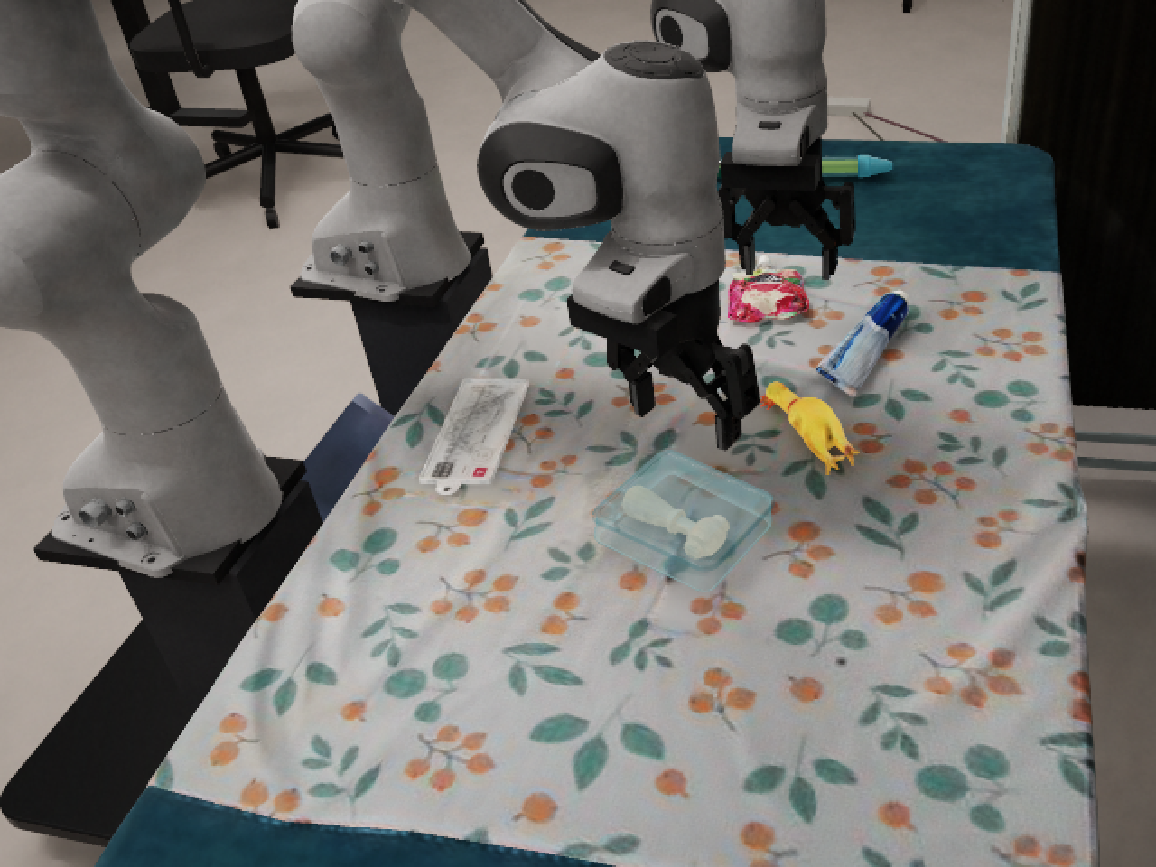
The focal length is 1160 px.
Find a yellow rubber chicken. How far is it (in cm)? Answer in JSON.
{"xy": [806, 412], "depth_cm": 117.5}
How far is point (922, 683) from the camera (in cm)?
93.5
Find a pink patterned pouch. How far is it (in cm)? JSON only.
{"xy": [766, 289], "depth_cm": 139.3}
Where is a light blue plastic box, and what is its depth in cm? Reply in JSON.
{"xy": [669, 568], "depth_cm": 104.3}
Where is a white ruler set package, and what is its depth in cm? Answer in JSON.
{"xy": [479, 427], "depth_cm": 124.4}
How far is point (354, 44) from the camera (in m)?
1.242
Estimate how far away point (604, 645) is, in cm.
99.4
